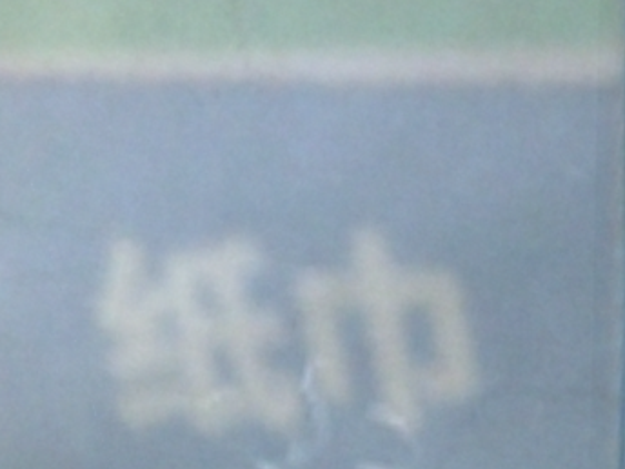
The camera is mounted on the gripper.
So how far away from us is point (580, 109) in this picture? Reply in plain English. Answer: Point (580, 109) has a depth from the camera of 0.106 m.
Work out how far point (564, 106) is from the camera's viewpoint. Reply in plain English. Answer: The distance from the camera to point (564, 106) comes out to 0.106 m.
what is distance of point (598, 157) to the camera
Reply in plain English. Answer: Along the camera's viewing axis, point (598, 157) is 0.107 m out.
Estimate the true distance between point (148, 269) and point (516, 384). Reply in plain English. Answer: The estimated distance from point (516, 384) to point (148, 269) is 0.035 m.
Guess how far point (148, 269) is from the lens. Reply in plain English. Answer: The depth of point (148, 269) is 0.103 m.
